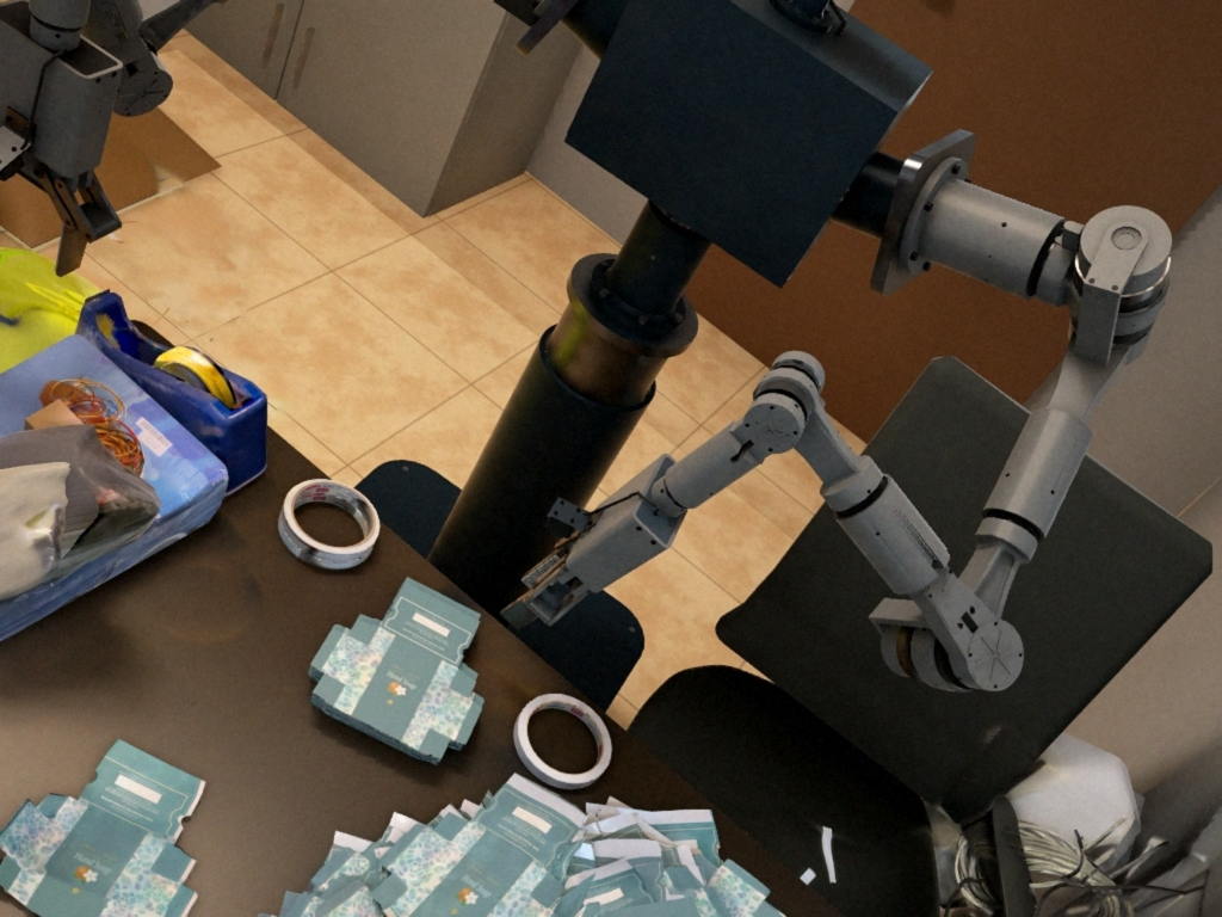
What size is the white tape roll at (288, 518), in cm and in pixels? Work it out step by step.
True span ≈ 9.6 cm
Edges: (285, 498), (374, 542)
Span in pixels = √((374 - 285)² + (542 - 498)²) = 99 px
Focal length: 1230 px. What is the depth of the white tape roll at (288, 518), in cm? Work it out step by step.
Distance = focal length × true span / span in pixels = 1230 × 9.6 / 99 = 119.3 cm
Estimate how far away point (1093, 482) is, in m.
1.573
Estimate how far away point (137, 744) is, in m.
0.986
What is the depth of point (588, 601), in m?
2.009
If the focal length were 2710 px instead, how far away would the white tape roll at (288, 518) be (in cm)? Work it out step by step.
Distance = focal length × true span / span in pixels = 2710 × 9.6 / 99 = 262.8 cm
